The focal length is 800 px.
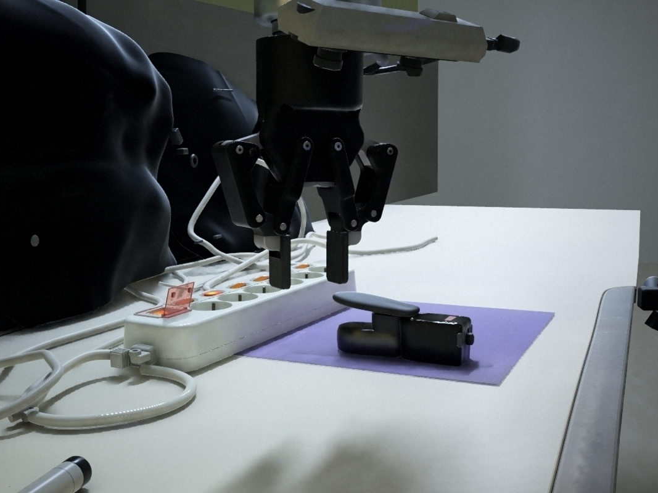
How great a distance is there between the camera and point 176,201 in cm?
120.3

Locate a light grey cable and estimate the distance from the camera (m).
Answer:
(192, 233), 1.155 m

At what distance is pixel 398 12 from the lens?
19.46 inches

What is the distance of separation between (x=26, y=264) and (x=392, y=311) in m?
0.399

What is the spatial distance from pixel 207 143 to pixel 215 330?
0.612 m

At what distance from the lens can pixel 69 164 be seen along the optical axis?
0.892m

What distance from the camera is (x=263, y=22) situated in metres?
0.559

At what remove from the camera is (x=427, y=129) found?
2.294 meters

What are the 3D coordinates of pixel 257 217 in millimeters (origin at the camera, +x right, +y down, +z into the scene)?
(-48, -19, 537)

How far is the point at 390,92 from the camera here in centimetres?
203.9

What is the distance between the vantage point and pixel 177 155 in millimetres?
1223

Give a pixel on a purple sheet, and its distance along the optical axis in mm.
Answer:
(497, 349), 730 mm

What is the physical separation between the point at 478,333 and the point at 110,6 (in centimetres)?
70.8

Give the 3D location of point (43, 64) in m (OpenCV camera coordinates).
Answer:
(-0.310, -0.198, 0.882)

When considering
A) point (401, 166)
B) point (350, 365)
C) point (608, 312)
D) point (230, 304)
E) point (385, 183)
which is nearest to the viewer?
point (385, 183)

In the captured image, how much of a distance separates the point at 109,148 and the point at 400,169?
1257 millimetres

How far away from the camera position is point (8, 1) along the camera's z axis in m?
0.893

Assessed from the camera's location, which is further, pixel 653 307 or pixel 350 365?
pixel 653 307

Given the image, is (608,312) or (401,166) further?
(401,166)
